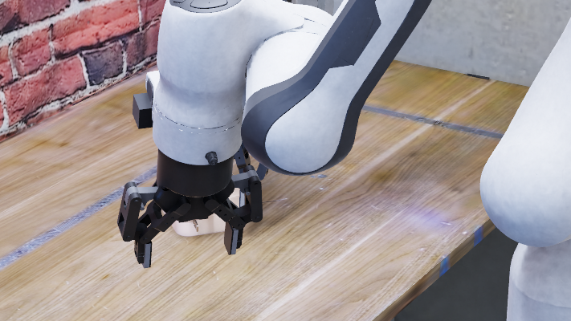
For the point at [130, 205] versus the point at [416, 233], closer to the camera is the point at [130, 205].
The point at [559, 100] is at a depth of 1.27 m.
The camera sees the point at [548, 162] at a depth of 1.25 m.
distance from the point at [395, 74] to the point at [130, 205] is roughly 1.13 m
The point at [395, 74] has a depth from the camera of 2.56 m.
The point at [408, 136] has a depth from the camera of 2.31 m.
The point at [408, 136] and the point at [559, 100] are 1.03 m apart.
